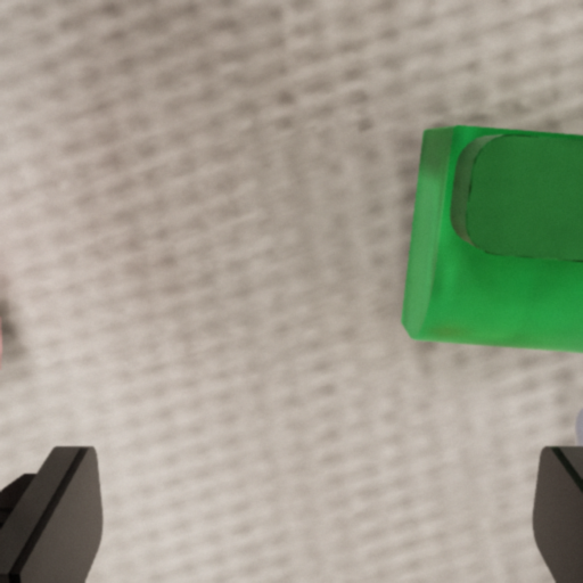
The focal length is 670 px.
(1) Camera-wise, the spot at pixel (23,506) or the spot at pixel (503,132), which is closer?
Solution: spot at pixel (23,506)
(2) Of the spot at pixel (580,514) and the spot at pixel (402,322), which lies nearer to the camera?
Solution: spot at pixel (580,514)
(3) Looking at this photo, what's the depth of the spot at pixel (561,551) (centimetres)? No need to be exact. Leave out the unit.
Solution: 12
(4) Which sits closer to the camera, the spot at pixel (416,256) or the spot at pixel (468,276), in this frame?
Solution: spot at pixel (468,276)
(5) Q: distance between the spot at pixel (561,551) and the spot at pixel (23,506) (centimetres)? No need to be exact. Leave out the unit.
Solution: 9
